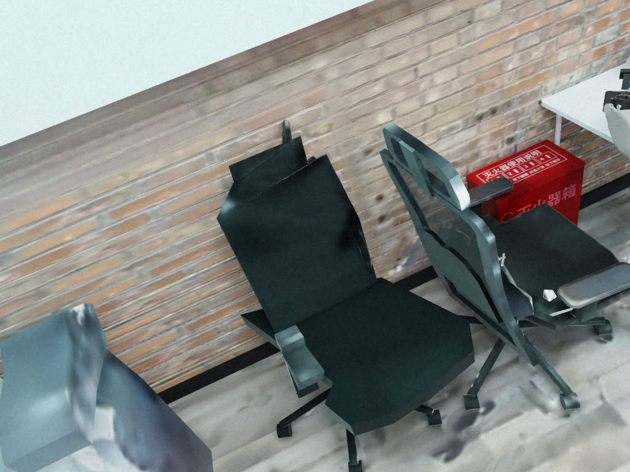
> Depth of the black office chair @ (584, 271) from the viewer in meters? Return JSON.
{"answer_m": 1.77}
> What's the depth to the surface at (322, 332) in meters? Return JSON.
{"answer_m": 1.90}
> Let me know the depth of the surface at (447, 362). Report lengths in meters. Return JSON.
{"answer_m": 1.68}
